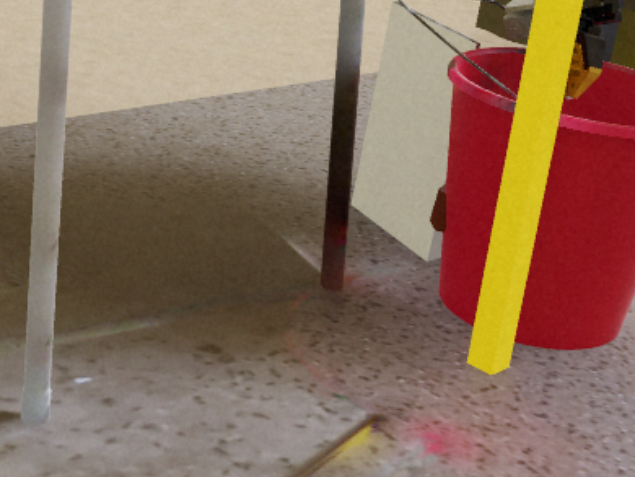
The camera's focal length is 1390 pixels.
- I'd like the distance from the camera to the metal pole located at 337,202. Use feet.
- 4.7 ft
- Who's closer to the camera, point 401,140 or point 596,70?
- point 596,70
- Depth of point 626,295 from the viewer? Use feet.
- 4.7 ft
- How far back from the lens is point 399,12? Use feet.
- 5.3 ft
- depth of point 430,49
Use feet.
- 5.2 ft
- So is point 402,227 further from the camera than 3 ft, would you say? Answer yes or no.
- yes
